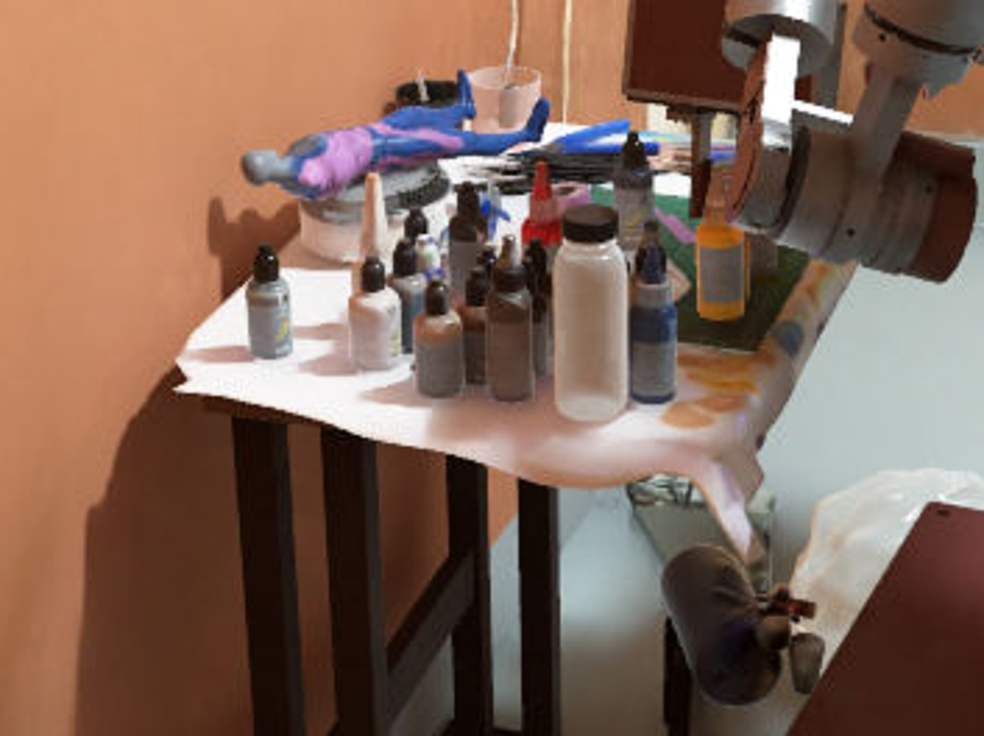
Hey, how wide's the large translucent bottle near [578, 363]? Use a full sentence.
The true width of the large translucent bottle near [578, 363] is 0.05 m.
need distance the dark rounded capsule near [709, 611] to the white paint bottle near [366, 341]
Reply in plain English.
Straight-line distance, the dark rounded capsule near [709, 611] to the white paint bottle near [366, 341]: 0.79 m.
